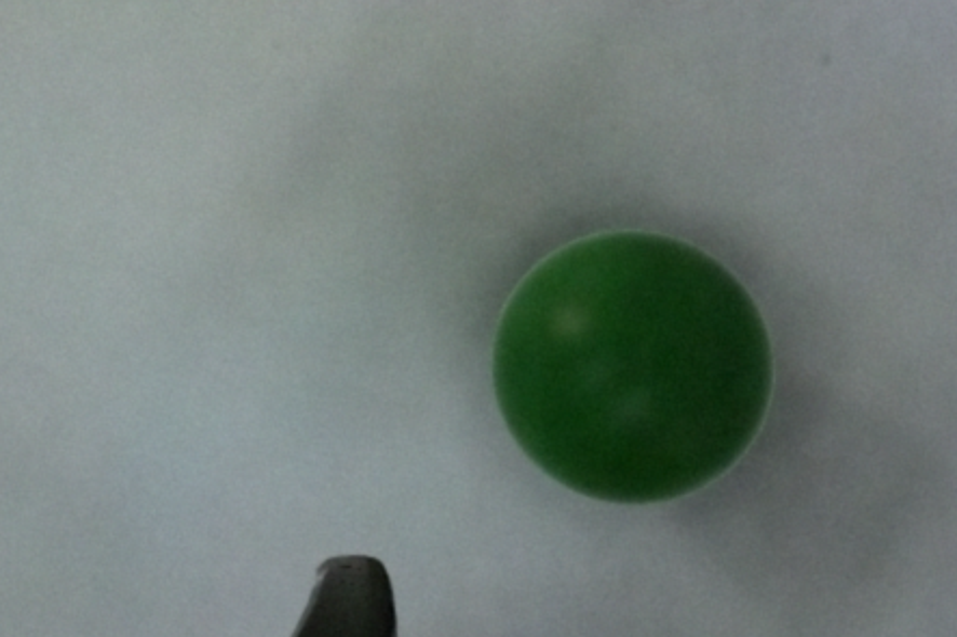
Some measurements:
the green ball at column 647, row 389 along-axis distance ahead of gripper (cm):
4.6
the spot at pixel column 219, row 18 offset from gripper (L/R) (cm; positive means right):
-6.5
